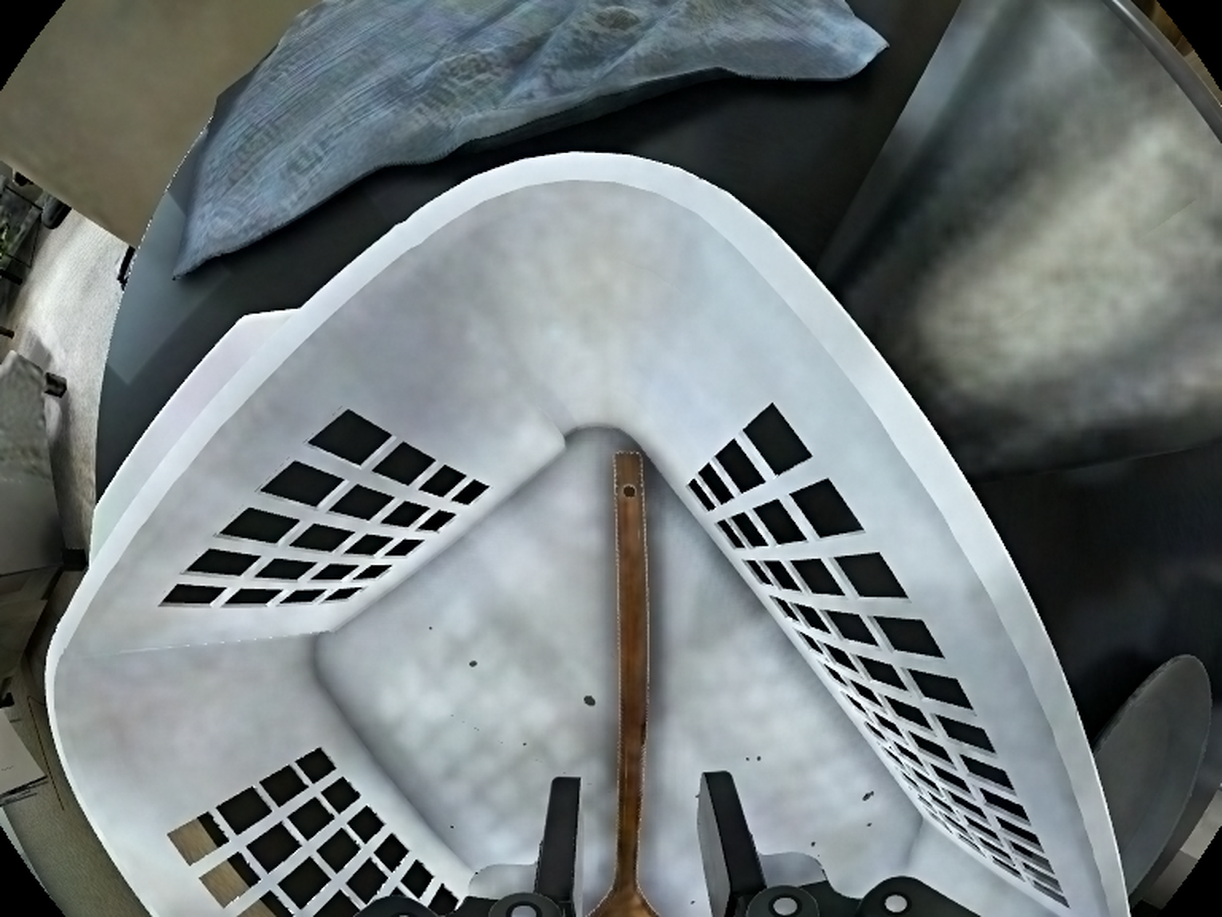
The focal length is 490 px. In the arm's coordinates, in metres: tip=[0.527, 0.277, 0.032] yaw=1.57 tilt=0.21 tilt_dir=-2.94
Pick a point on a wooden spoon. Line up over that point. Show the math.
Wooden spoon: at (637, 658)
Spot straight below the gripper: (639, 732)
Error right in the picture ≈ -0.001 m
Error up in the picture ≈ 0.026 m
Picture right, in the arm's axes = (cos(yaw), sin(yaw)) = (cos(1.57), sin(1.57)) = (0.001, 1.000)
Picture up, in the arm's axes = (-sin(yaw), cos(yaw)) = (-1.000, 0.001)
Move = error right × picture right + error up × picture up = -0.001 × (0.001, 1.000) + 0.026 × (-1.000, 0.001) = (-0.026, -0.001) m
Target = tip + move = (0.527, 0.277) + (-0.026, -0.001) = (0.501, 0.276) m
Distance to move = √((-0.026)² + (-0.001)²) = 0.026 m
Lined up before the move (within 0.02 m)? 0.026 ≥ 0.02, so no
